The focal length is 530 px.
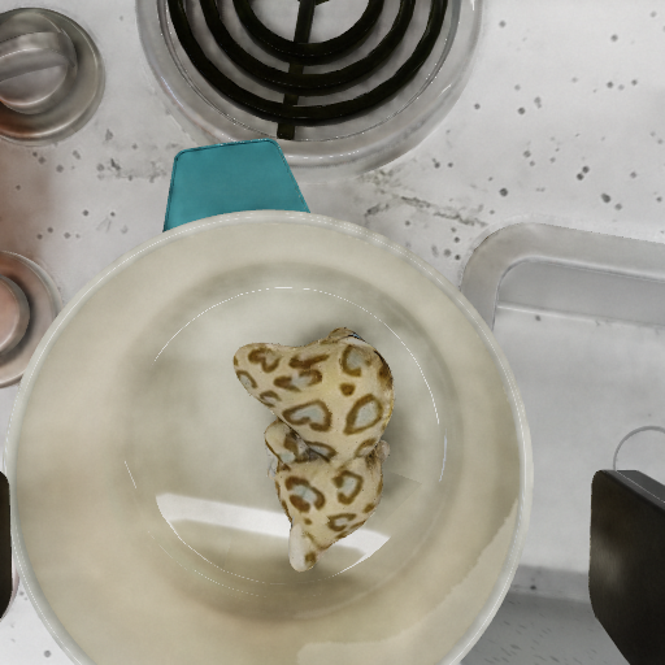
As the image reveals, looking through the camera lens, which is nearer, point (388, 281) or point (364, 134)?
point (388, 281)

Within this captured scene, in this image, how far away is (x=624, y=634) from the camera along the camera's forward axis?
6.8cm

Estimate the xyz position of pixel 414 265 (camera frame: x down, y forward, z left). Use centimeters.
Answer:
(-1.6, 12.6, -2.0)

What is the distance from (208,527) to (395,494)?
64 mm

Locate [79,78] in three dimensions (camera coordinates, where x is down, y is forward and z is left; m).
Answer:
(-0.097, 0.202, 0.096)

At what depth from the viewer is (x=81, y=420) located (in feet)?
0.50

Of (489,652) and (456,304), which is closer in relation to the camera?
(456,304)

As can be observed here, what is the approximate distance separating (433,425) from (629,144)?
0.14m

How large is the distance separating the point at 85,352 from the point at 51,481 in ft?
0.11

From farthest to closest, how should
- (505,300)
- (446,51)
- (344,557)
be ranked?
1. (505,300)
2. (446,51)
3. (344,557)

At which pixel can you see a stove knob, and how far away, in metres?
[27,75], 0.195 metres

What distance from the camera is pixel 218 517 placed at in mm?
178

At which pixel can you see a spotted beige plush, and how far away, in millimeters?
[325,457], 150 millimeters

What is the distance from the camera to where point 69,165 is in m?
0.20

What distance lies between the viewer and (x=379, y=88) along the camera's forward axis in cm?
19.1

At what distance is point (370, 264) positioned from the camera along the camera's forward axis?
148mm

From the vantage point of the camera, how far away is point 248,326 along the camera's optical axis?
18.1 centimetres

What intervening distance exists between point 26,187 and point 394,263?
0.16 metres

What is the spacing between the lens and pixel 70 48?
197 mm
